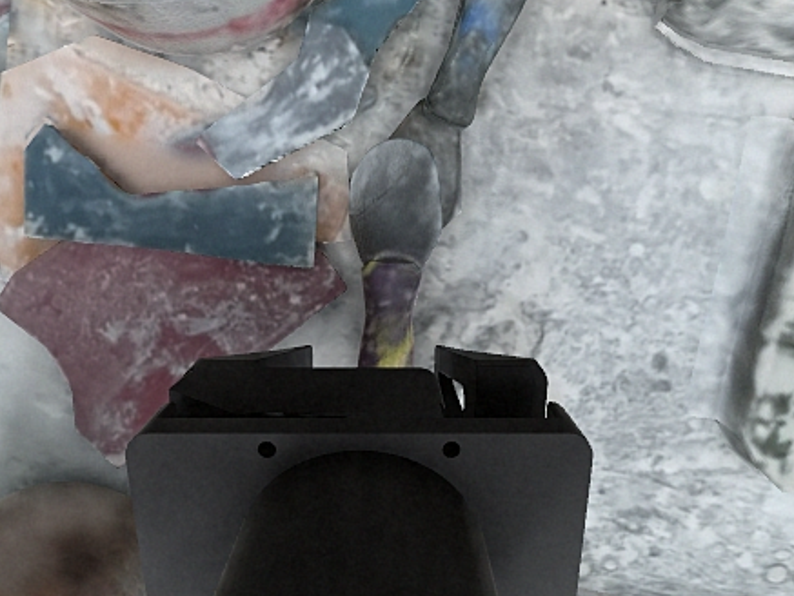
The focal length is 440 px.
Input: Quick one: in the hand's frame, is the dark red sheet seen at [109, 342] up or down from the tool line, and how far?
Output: Down 1.7 cm
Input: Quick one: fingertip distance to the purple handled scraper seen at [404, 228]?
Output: Roughly 8.3 cm
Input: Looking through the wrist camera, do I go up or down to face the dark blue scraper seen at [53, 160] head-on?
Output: Up
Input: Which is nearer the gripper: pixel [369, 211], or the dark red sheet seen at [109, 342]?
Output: Pixel [369, 211]
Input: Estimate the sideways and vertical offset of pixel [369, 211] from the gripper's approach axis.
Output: Left 0.4 cm, then up 5.9 cm
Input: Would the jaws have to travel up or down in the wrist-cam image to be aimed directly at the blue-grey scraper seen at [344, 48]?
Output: Up
